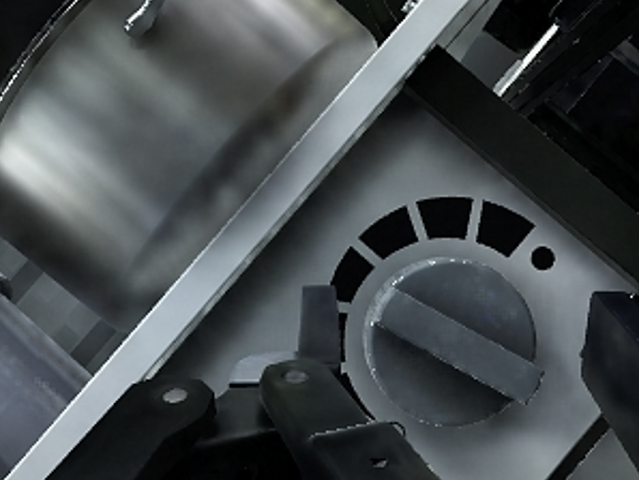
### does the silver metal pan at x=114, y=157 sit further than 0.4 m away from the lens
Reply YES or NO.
NO

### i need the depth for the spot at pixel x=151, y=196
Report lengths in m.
0.171

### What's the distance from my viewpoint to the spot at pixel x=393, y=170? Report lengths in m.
0.191

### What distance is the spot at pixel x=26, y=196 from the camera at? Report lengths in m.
0.181

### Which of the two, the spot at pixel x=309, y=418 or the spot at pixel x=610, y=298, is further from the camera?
spot at pixel x=610, y=298

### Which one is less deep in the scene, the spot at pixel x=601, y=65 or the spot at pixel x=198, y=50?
spot at pixel x=198, y=50

